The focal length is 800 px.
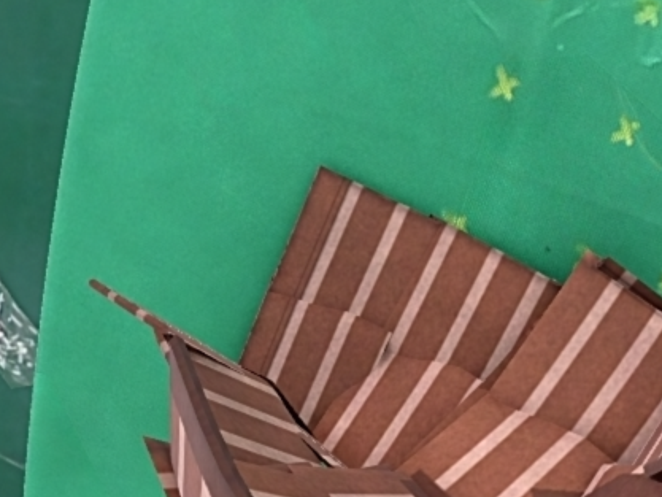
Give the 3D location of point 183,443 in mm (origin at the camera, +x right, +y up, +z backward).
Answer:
(-40, -53, -209)

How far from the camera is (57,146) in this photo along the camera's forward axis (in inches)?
48.10

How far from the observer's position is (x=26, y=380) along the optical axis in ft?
4.415

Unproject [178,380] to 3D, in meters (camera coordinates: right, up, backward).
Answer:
(-0.040, -0.034, -0.205)

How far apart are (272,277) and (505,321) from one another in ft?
0.422

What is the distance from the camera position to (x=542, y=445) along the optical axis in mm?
348

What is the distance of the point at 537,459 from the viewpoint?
34.3cm

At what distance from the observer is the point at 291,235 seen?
0.426 m

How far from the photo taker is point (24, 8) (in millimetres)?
1182

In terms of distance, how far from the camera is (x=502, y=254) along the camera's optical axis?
0.393m

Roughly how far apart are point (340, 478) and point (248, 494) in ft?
0.480

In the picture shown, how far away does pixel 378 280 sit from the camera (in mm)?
417

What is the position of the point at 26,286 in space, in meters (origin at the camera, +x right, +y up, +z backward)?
(-0.520, -0.063, -1.301)

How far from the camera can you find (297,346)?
434 millimetres
